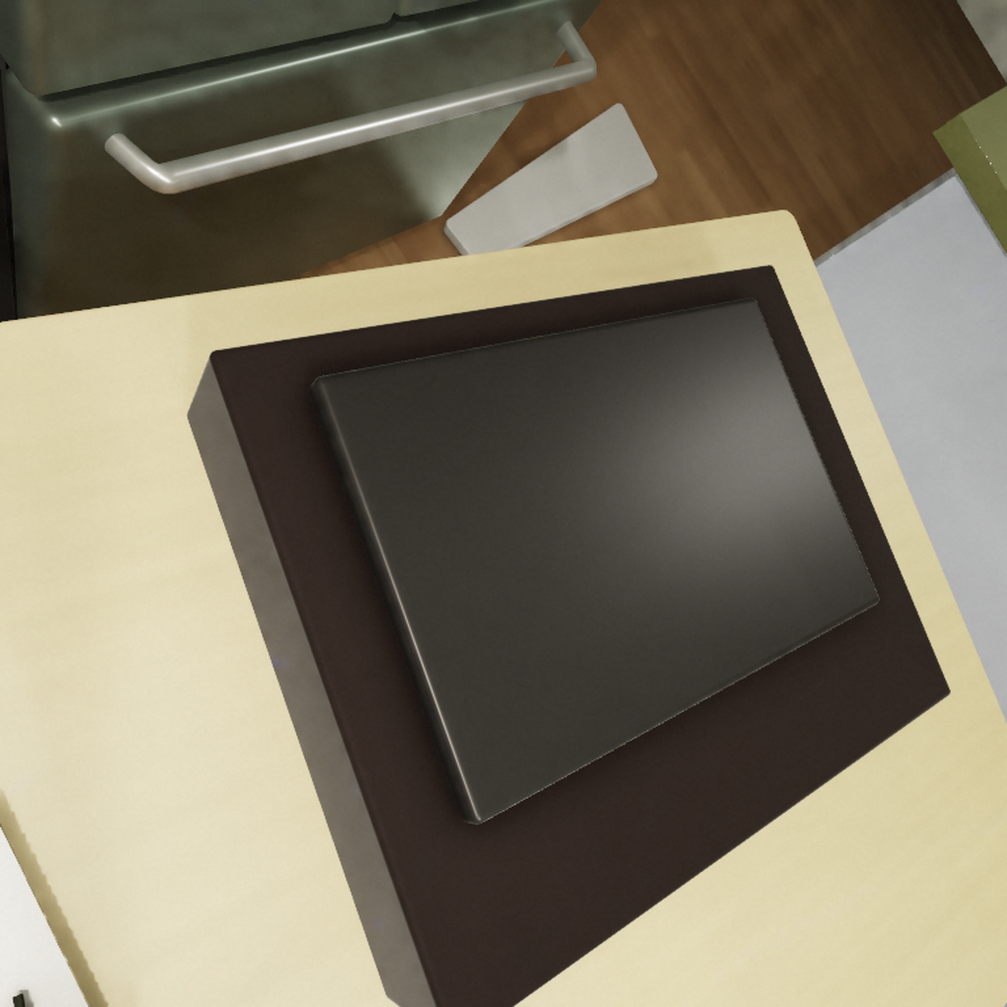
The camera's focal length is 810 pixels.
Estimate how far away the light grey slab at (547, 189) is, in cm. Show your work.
True size ~ 16.4 cm
Endpoints: (529, 163), (570, 222)
Apparent size = sqrt((570 - 529)**2 + (222 - 163)**2) = 72 px
Depth = focal length * true size / apparent size = 810 * 16.4 / 72 = 184.5 cm
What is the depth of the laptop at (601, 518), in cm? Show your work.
True size ~ 23.4 cm
Endpoints: (536, 337), (673, 716)
Apparent size = sqrt((673 - 536)**2 + (716 - 337)**2) = 403 px
Depth = focal length * true size / apparent size = 810 * 23.4 / 403 = 47.0 cm
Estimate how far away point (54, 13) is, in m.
0.637
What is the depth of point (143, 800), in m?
0.425
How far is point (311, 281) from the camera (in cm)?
55.0
